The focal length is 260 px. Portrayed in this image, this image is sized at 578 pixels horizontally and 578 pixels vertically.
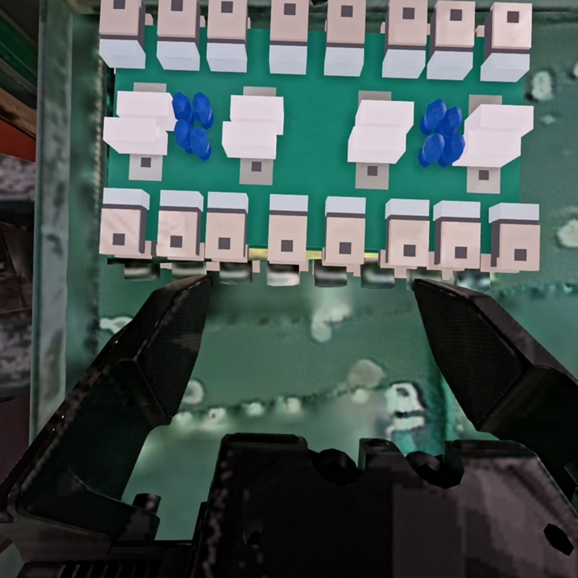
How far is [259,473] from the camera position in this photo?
0.99 inches

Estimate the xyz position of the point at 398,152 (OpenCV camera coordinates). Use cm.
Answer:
(4.1, -5.1, 9.6)

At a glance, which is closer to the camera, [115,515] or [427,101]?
[115,515]

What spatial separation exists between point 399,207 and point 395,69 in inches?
2.18

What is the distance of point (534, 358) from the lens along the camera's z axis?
0.185 ft

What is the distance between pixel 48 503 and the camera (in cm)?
3.9

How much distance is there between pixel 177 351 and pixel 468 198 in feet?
0.399

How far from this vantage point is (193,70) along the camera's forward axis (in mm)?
104

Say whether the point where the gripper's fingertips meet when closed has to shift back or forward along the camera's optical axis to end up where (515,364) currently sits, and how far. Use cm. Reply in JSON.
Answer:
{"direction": "back", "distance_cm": 5.0}

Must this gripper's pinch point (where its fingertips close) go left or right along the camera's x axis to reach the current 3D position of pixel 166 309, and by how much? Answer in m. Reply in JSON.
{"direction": "left", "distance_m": 0.043}

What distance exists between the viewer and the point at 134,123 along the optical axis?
0.312 ft

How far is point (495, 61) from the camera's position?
98mm

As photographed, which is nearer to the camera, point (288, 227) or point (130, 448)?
point (130, 448)

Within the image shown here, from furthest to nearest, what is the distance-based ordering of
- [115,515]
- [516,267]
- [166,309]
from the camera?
1. [516,267]
2. [166,309]
3. [115,515]

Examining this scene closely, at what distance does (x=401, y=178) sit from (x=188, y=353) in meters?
0.104

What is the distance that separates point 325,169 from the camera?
104mm

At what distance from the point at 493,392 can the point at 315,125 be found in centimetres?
10.9

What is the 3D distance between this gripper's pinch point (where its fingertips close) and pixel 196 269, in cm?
5.4

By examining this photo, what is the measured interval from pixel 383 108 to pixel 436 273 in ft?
0.235

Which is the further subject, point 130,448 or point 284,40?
point 284,40

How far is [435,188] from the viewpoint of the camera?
10.3cm

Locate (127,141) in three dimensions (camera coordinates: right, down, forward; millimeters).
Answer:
(-60, -55, 96)

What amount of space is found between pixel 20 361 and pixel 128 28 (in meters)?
0.340

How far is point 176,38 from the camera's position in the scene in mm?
99

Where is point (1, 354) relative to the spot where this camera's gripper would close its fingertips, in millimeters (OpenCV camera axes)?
(-312, 71, 161)

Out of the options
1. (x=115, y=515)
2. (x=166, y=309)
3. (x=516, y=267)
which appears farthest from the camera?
(x=516, y=267)

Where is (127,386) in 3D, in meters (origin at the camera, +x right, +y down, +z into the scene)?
(-0.037, 0.023, 0.059)
